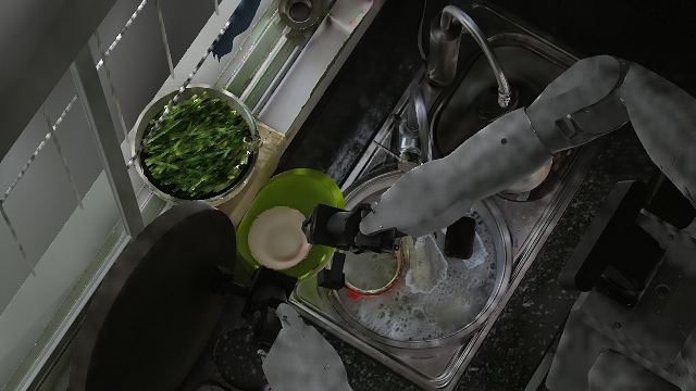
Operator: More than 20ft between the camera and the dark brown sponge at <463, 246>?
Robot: no
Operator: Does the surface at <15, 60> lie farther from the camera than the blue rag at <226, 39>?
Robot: no
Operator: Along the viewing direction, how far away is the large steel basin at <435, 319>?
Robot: 12.4ft
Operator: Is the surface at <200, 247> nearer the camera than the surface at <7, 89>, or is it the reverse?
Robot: the surface at <7, 89>
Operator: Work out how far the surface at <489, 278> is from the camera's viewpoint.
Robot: 12.5ft
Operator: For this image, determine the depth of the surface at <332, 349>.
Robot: 11.2ft
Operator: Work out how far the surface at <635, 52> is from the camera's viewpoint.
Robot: 12.8ft
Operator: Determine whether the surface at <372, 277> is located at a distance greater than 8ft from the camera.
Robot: yes
